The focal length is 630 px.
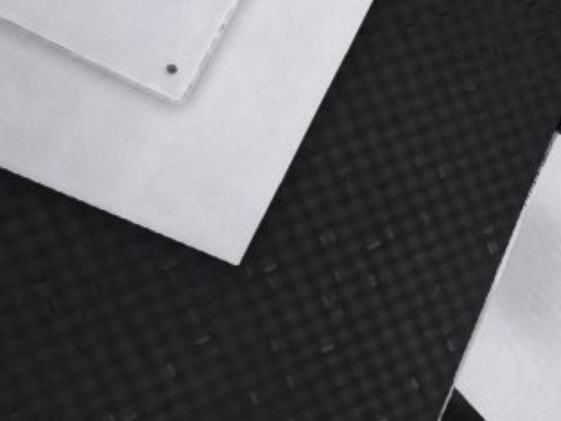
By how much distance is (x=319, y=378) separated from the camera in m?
0.29

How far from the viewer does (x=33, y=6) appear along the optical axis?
9.46 inches

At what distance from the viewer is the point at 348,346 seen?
0.939 feet

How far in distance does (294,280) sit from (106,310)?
0.07 meters

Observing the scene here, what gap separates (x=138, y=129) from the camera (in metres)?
0.26

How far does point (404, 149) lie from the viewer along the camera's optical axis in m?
0.28

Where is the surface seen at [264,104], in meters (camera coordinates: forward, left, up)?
(0.261, 0.004, 0.045)

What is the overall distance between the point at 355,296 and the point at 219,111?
9.9cm

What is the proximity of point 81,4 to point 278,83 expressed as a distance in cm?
7.7

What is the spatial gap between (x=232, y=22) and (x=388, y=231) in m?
0.11

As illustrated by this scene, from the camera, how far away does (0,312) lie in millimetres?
270

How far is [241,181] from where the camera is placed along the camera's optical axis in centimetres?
26.4

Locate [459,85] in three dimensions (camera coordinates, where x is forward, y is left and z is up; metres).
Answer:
(0.274, -0.083, 0.058)

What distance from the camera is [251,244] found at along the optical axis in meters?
0.28

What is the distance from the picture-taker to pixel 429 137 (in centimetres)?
27.6

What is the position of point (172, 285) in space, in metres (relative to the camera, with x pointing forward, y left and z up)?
(0.275, 0.038, -0.027)
